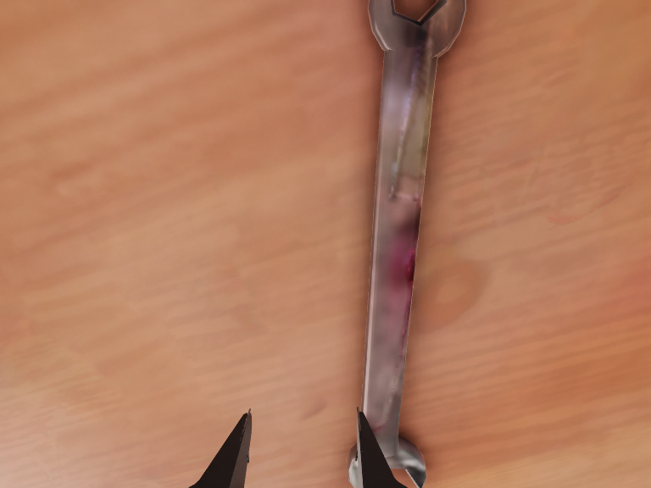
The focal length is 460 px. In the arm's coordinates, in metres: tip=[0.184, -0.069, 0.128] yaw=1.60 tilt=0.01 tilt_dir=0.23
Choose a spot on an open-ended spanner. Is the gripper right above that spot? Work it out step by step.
Open-ended spanner: at (393, 274)
Going straight down, the gripper lands at: (306, 343)
Error right in the image ≈ 0.027 m
Error up in the image ≈ 0.032 m
Image right, in the arm's axes = (cos(yaw), sin(yaw)) = (cos(1.60), sin(1.60)) = (-0.029, 1.000)
Image up, in the arm's axes = (-sin(yaw), cos(yaw)) = (-1.000, -0.029)
Move = error right × image right + error up × image up = 0.027 × (-0.029, 1.000) + 0.032 × (-1.000, -0.029) = (-0.033, 0.026) m
Goal = tip + move = (0.184, -0.069) + (-0.033, 0.026) = (0.151, -0.043) m
Distance to move = √((-0.033)² + 0.026²) = 0.042 m
Lined up (within 0.02 m)? 0.042 ≥ 0.02, so no
